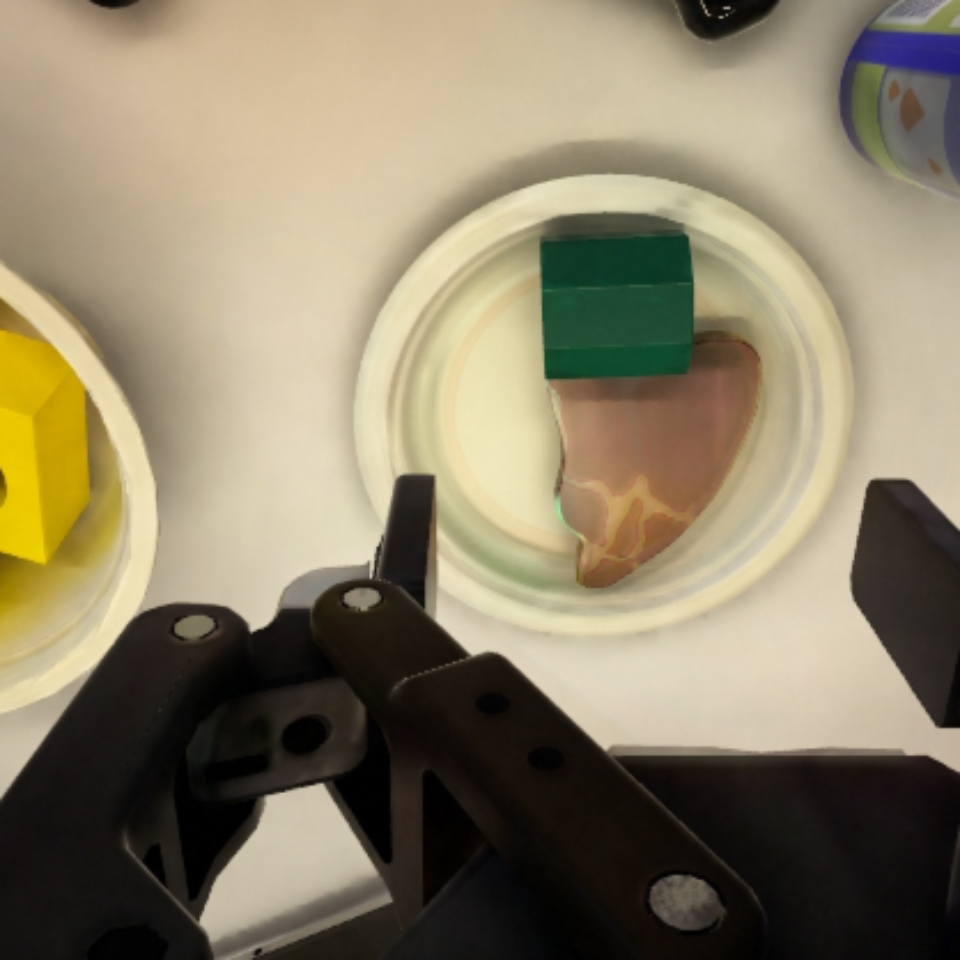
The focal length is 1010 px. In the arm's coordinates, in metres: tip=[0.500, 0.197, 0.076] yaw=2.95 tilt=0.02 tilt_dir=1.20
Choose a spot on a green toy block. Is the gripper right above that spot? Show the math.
Green toy block: at (607, 318)
Going straight down, the gripper lands at: (582, 329)
Gap right in the picture ~ 0.006 m
Gap up in the picture ~ 0.003 m
Picture right, in the arm's axes = (cos(yaw), sin(yaw)) = (cos(2.95), sin(2.95)) = (-0.982, 0.190)
Picture up, in the arm's axes = (-sin(yaw), cos(yaw)) = (-0.190, -0.982)
Move = gap right * picture right + gap up * picture up = 0.006 * (-0.982, 0.190) + 0.003 * (-0.190, -0.982) = (-0.006, -0.002) m
Target = tip + move = (0.500, 0.197) + (-0.006, -0.002) = (0.494, 0.195) m
Distance to move = sqrt((-0.006)**2 + (-0.002)**2) = 0.006 m
Lined up (within 0.02 m)? 0.006 < 0.02, so yes
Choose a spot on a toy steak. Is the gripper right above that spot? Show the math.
Toy steak: at (676, 435)
Going straight down, the gripper lands at: (582, 329)
Gap right in the picture ~ 0.033 m
Gap up in the picture ~ -0.041 m
Picture right, in the arm's axes = (cos(yaw), sin(yaw)) = (cos(2.95), sin(2.95)) = (-0.982, 0.190)
Picture up, in the arm's axes = (-sin(yaw), cos(yaw)) = (-0.190, -0.982)
Move = gap right * picture right + gap up * picture up = 0.033 * (-0.982, 0.190) + (-0.041) * (-0.190, -0.982) = (-0.025, 0.047) m
Target = tip + move = (0.500, 0.197) + (-0.025, 0.047) = (0.475, 0.244) m
Distance to move = sqrt((-0.025)**2 + 0.047**2) = 0.053 m
Lined up (within 0.02 m)? 0.053 >= 0.02, so no
